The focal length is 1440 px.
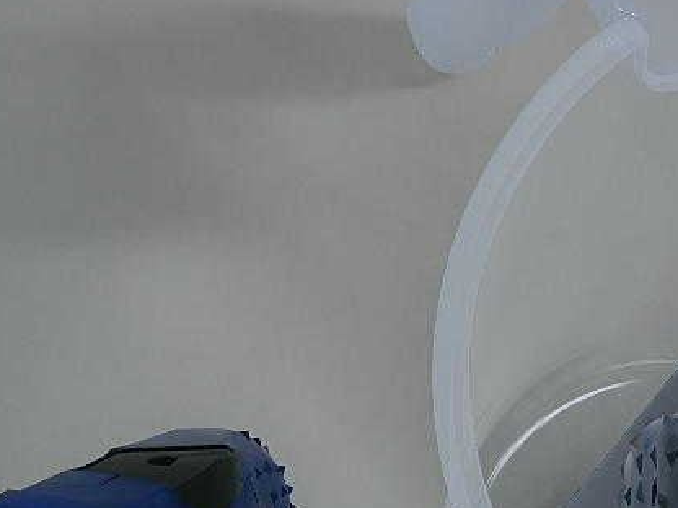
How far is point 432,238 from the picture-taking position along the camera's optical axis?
223mm

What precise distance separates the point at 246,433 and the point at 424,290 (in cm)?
11.1

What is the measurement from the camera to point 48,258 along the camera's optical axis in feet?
0.717

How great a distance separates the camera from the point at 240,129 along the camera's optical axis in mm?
229

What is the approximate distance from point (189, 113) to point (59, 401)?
0.166ft

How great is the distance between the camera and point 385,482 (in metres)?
0.207

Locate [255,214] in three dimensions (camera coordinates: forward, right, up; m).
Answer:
(0.223, -0.013, 0.006)

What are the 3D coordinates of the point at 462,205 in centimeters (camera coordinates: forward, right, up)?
(22.6, 1.9, 0.8)

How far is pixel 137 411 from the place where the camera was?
0.209 m

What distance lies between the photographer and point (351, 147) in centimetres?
22.9

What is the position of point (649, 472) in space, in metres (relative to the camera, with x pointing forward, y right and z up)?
(0.104, 0.023, -0.016)

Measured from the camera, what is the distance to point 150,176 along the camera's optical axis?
0.225 meters

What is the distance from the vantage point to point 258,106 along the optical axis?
0.758ft

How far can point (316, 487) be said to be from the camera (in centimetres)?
20.6

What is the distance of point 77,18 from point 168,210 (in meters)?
0.037
